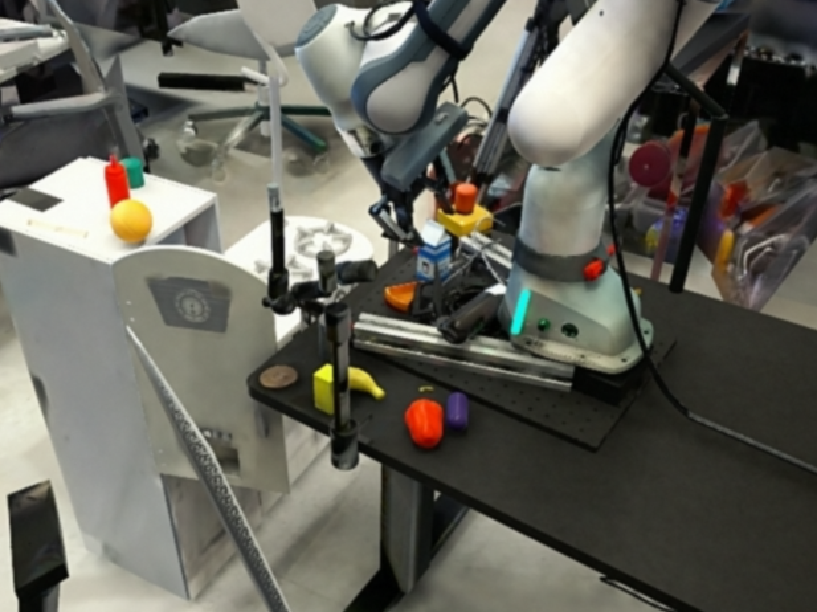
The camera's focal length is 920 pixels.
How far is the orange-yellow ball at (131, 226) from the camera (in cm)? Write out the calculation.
Actual size ≈ 6.3 cm
Opposite edges: (131, 200), (131, 242)
Size in pixels = 242 − 200 = 42 px
Distance = focal length × actual size / size in pixels = 920 × 6.3 / 42 = 138.0 cm
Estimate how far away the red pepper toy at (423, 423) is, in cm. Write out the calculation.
Actual size ≈ 6.3 cm
Opposite edges: (423, 400), (423, 446)
Size in pixels = 446 − 400 = 46 px
Distance = focal length × actual size / size in pixels = 920 × 6.3 / 46 = 126.0 cm
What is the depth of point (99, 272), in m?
1.416
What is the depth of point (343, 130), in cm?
119.7
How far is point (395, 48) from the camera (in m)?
1.035
